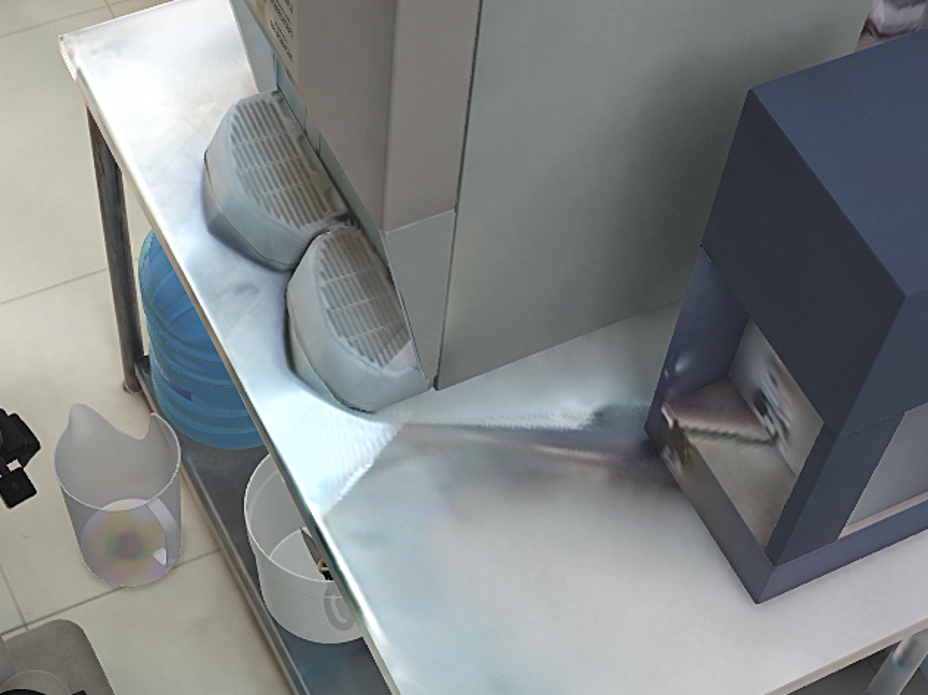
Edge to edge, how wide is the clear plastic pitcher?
0.18 m

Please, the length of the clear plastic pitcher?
0.25 m

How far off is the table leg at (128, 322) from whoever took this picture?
2.82 m

